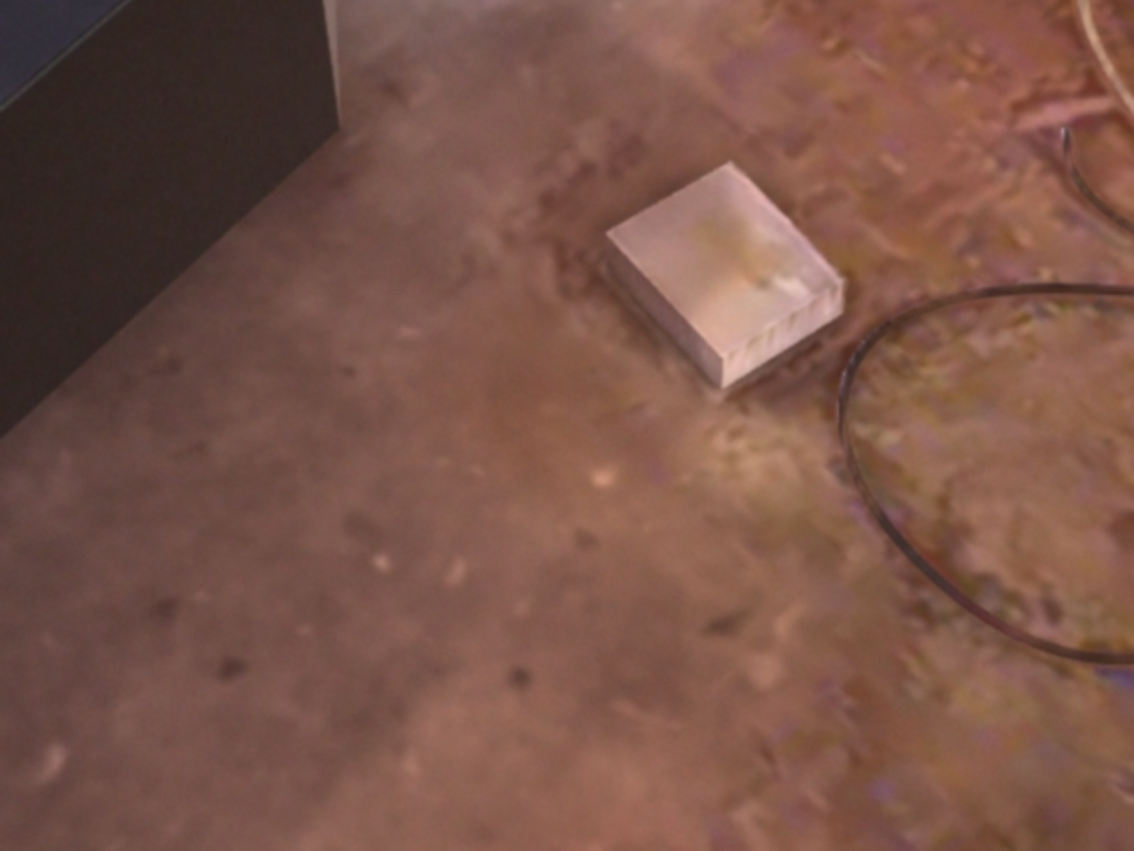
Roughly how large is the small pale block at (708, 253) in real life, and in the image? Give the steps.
Actual size ≈ 9.4 cm
Edge pixels: (660, 202), (793, 344)
Size in pixels = √((793 − 660)² + (344 − 202)²) = 195 px
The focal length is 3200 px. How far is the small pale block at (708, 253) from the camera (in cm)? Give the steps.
Depth = focal length × actual size ÷ size in pixels = 3200 × 9.4 ÷ 195 = 154.3 cm
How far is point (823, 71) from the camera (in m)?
1.615
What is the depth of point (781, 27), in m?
1.630
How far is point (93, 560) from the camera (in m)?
1.473
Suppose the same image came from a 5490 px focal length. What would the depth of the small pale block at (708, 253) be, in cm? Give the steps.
Depth = focal length × actual size ÷ size in pixels = 5490 × 9.4 ÷ 195 = 264.6 cm
